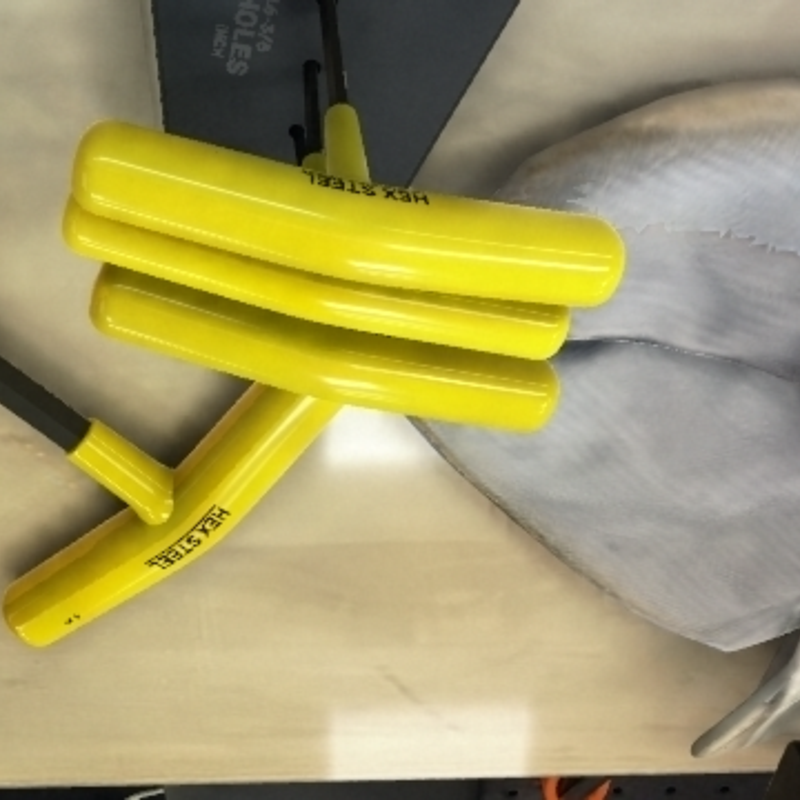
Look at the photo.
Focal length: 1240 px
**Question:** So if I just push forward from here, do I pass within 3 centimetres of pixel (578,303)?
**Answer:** No.

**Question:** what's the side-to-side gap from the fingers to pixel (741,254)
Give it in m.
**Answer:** My estimate is 0.101 metres to the right.

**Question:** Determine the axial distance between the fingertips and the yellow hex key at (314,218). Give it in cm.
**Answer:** About 6.9 centimetres.

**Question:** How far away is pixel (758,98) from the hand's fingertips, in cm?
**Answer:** I'd put it at 21.0 centimetres.

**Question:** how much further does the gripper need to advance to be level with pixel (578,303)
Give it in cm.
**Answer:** Close to 7.2 centimetres.

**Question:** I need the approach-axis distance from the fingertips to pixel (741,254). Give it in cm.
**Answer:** About 15.4 centimetres, forward only.

